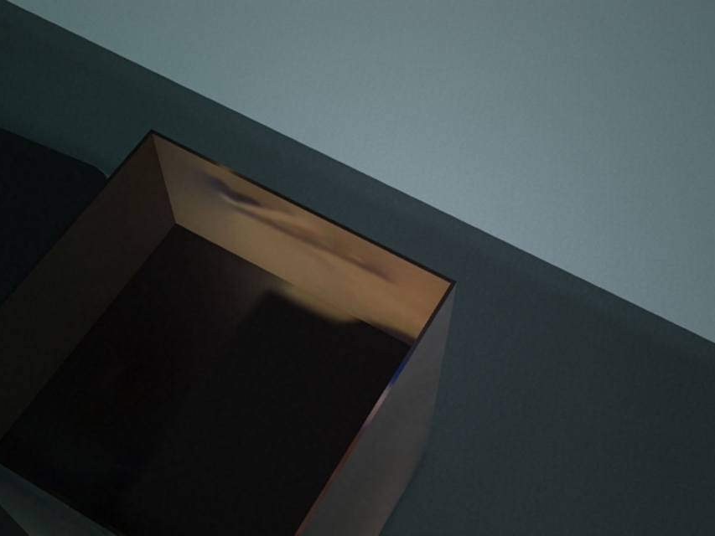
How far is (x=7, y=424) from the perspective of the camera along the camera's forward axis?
1.267m

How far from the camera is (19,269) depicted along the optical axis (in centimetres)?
149.3

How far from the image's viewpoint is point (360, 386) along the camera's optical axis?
1.308 meters

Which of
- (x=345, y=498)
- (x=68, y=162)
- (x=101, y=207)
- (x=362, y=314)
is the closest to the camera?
(x=345, y=498)

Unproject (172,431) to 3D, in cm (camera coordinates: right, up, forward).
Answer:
(-22.8, -20.1, 127.6)

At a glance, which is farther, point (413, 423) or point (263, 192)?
point (413, 423)

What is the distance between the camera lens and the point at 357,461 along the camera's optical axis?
3.636 ft

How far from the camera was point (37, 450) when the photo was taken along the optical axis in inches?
49.70

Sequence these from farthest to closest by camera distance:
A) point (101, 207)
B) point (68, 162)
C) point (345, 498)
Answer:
point (68, 162) → point (101, 207) → point (345, 498)

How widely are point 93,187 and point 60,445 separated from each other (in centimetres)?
45.9

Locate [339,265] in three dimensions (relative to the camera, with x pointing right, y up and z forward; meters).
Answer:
(-0.023, 0.004, 1.267)

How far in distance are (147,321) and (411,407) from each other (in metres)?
0.363

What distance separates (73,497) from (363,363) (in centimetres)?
38.6

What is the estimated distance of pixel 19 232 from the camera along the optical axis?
5.004 ft

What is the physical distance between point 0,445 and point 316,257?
17.55 inches

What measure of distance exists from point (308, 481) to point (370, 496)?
10.6 cm

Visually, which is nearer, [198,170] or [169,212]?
[198,170]

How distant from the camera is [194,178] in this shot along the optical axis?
1294mm

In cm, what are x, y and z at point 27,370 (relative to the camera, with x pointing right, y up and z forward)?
(-39.6, -12.3, 125.1)

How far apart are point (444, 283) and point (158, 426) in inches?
15.89

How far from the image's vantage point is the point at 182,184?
1.324 m

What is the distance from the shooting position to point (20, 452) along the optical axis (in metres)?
1.261

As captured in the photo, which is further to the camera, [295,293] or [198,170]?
[295,293]
